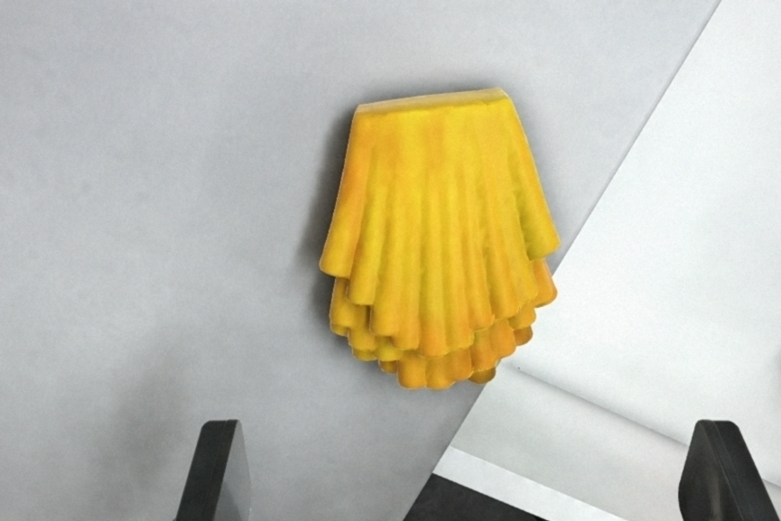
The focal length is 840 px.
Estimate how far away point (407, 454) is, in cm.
22.4
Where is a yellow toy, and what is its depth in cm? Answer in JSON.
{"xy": [467, 188], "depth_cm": 17.0}
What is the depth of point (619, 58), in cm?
18.0
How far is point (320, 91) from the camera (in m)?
0.183
